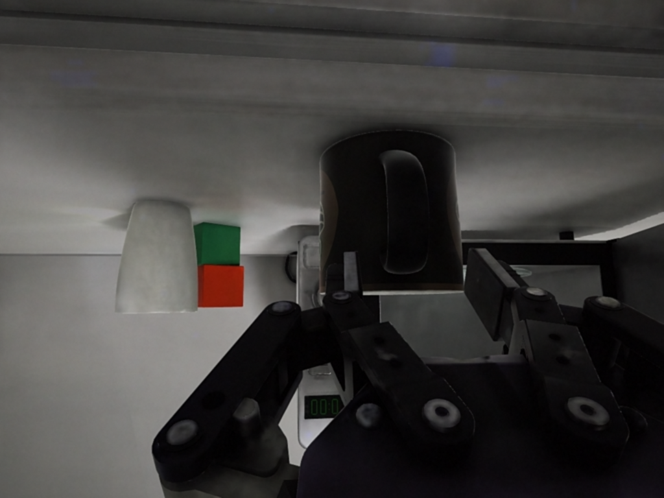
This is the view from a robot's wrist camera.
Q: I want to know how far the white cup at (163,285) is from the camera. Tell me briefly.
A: About 33.2 cm.
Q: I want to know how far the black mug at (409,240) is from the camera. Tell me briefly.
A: About 16.4 cm.
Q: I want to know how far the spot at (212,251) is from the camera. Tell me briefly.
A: About 44.9 cm.
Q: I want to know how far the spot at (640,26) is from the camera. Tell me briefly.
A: About 22.6 cm.
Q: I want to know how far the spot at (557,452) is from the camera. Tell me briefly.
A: About 6.8 cm.
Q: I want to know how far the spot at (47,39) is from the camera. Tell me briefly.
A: About 20.1 cm.
